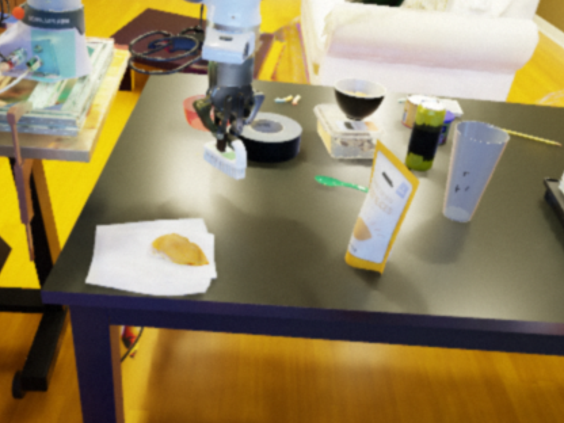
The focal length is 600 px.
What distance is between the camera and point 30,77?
1286 millimetres

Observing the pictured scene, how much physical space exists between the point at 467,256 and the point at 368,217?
22.6 centimetres

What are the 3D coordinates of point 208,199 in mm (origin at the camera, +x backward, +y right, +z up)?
(-1109, -137, 21)

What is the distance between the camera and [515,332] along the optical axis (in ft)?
3.14

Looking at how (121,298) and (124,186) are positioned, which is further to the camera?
(124,186)

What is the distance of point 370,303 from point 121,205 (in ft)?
1.56

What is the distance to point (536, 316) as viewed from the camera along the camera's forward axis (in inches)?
35.97

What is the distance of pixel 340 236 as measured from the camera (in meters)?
1.05

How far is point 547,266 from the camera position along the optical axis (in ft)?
3.39

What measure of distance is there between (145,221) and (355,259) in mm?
362

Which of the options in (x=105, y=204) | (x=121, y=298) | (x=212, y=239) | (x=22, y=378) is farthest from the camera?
(x=22, y=378)

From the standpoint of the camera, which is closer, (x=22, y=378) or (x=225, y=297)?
(x=225, y=297)

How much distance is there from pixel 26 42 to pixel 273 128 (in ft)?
1.81

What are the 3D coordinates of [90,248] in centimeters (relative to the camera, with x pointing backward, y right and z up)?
(-94.7, -30.6, -5.9)

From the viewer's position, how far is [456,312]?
35.55 inches

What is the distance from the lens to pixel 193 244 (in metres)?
0.96

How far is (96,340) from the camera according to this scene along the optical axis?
37.18 inches
